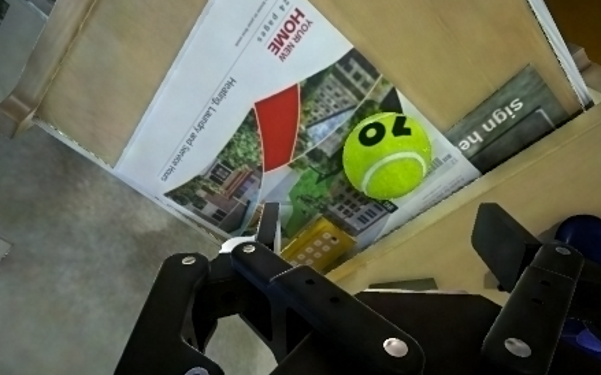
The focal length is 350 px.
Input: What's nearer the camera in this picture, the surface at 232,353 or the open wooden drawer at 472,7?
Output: The open wooden drawer at 472,7.
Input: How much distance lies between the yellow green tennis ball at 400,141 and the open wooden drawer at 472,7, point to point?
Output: Around 10.6 cm.
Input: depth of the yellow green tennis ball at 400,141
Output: Around 24.6 cm.
